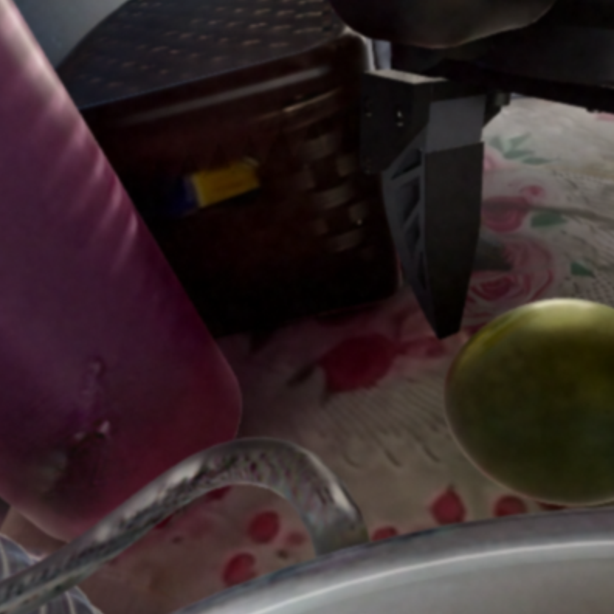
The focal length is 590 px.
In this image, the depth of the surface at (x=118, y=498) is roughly 21.3 centimetres.
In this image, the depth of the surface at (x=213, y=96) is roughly 21.5 centimetres.
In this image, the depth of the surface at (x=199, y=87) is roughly 21.6 centimetres.
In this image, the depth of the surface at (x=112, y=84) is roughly 24.9 centimetres.
